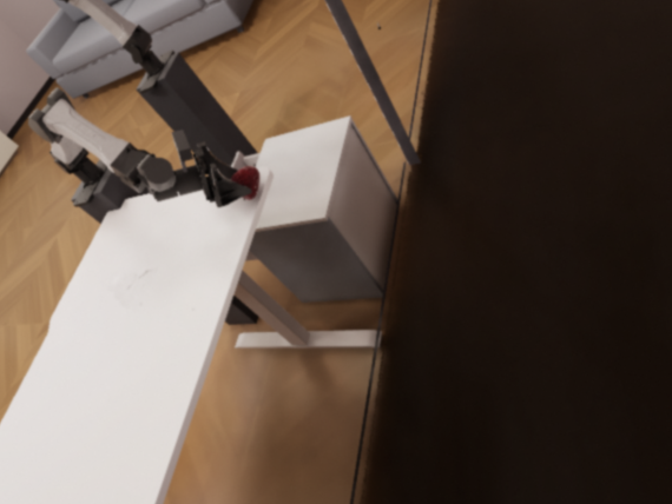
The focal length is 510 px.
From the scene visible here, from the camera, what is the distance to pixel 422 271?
176.0 cm

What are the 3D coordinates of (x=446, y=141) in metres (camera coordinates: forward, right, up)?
(2.071, 0.437, 0.442)

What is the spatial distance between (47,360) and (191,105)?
3.272ft

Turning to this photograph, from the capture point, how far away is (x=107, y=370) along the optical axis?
105.8 cm

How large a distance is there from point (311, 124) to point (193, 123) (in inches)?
34.95

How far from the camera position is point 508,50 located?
222.0cm

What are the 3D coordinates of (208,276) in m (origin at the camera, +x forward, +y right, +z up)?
(1.085, -0.279, -0.052)

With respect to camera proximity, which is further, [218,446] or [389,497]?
[218,446]

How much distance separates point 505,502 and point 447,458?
171 millimetres

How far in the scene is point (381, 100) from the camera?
183.9 centimetres

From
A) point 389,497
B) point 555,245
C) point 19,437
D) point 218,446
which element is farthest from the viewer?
point 218,446

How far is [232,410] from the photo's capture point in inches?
70.01

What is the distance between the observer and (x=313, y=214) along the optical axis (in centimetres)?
147.4

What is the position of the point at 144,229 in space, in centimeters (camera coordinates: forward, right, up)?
(132.0, -51.2, 6.2)

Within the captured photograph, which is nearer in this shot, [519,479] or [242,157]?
[519,479]

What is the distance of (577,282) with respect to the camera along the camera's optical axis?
1.501 meters

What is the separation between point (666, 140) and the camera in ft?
5.370

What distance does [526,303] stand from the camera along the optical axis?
1.531m

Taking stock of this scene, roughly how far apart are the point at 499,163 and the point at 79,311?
4.830 feet

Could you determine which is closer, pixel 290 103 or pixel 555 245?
pixel 555 245

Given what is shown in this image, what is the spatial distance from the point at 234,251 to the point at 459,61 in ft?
5.539

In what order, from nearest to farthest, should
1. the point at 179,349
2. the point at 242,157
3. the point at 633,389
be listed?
the point at 179,349 < the point at 633,389 < the point at 242,157

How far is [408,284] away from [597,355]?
60.0cm
